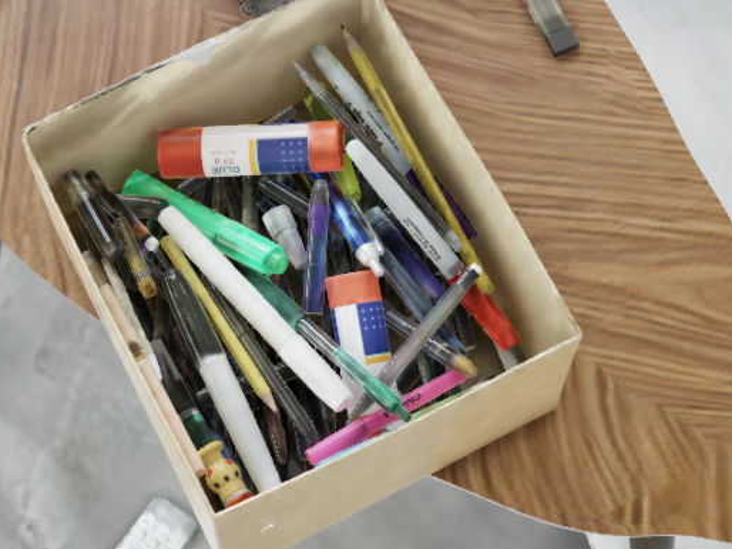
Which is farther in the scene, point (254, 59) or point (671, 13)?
point (671, 13)

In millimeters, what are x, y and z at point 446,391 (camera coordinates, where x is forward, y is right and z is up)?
(1035, 43, -63)

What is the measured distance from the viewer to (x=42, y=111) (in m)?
1.099

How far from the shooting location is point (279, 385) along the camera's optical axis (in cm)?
98.4

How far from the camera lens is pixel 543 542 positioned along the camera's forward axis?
148.8 cm

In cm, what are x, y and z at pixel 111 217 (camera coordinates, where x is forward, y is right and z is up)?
(101.9, -13.4, 3.0)

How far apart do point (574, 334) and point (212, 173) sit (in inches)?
8.68

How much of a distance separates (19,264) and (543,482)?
2.204ft

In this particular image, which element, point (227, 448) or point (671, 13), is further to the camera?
point (671, 13)

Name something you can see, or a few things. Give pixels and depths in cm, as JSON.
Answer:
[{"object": "white remote", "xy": [157, 526], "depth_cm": 148.4}, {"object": "navy pen", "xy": [416, 268], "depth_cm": 101.4}, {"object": "white marker", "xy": [247, 304], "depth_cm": 99.3}]

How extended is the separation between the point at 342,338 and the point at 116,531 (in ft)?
1.840

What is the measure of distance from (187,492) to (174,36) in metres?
0.282

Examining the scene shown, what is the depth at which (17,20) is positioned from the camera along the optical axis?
1.122 meters

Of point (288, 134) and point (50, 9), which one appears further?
point (50, 9)

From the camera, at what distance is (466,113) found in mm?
1103

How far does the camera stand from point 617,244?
1073 mm

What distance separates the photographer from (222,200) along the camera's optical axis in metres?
1.043

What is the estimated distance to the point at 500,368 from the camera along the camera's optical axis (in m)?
1.040
